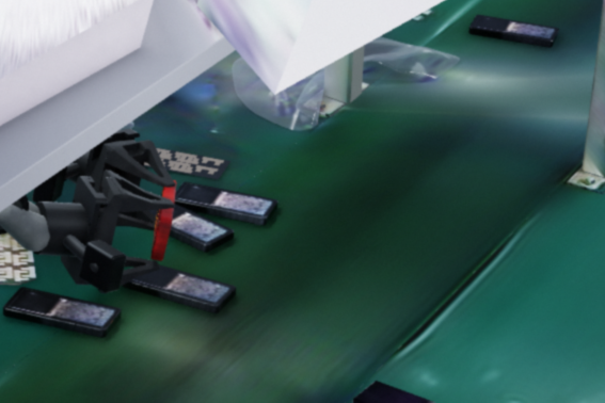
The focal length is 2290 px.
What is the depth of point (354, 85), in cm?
310.1
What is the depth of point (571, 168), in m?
2.98
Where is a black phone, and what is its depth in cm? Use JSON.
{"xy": [541, 31], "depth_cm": 334.0}
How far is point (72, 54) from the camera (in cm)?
187.3
